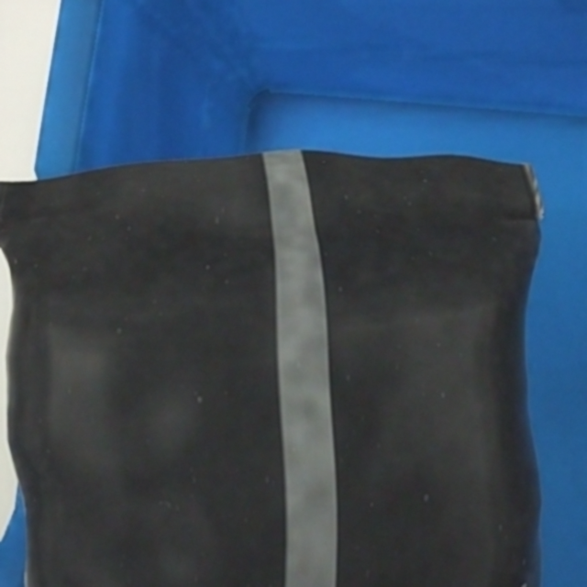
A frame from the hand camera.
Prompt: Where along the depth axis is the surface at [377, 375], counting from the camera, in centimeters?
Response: The depth is 8.6 cm.

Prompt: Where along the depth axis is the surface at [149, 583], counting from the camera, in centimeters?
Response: The depth is 8.5 cm.

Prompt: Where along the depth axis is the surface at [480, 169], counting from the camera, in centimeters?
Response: The depth is 10.6 cm.

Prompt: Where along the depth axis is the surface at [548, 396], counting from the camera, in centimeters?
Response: The depth is 20.7 cm.

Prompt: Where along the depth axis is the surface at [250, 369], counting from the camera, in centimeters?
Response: The depth is 8.5 cm.

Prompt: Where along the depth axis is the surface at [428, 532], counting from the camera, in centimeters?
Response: The depth is 8.5 cm.

